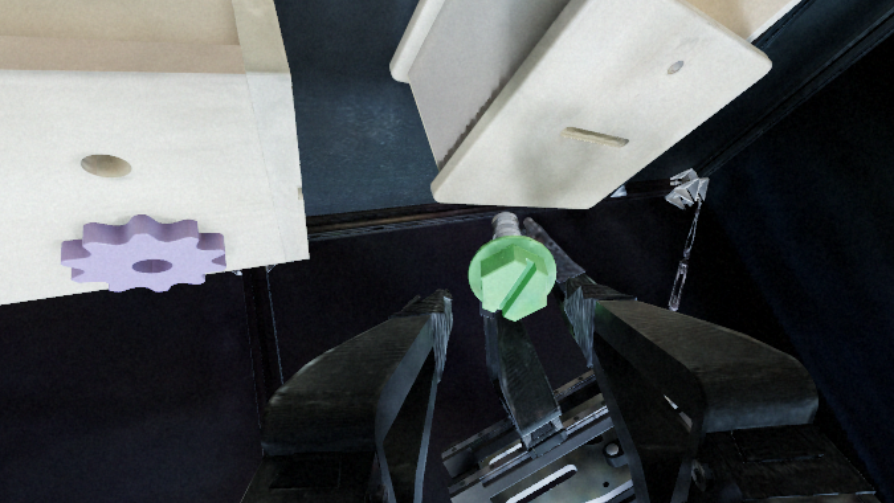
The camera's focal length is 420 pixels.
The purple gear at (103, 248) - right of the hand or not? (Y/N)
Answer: N
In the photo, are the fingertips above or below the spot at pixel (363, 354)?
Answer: above
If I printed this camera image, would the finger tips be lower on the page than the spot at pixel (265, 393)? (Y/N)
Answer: N
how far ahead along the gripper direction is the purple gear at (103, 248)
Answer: 15mm
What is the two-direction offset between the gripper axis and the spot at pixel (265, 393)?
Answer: 184mm left, 185mm down
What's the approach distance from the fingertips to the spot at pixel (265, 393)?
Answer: 123mm
